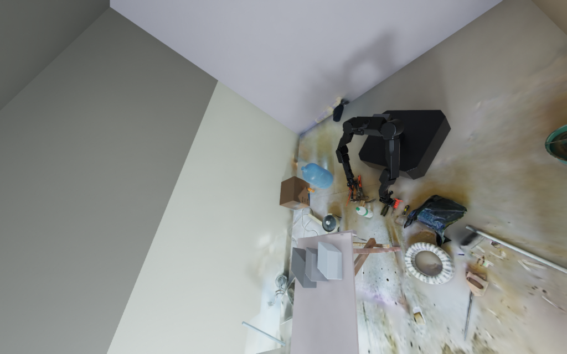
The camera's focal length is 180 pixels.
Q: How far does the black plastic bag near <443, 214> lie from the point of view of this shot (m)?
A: 1.37 m
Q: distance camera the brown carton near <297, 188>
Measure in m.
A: 2.59 m
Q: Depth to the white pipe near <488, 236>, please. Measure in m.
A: 1.24 m
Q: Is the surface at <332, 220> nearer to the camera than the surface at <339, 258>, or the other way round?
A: the surface at <339, 258>
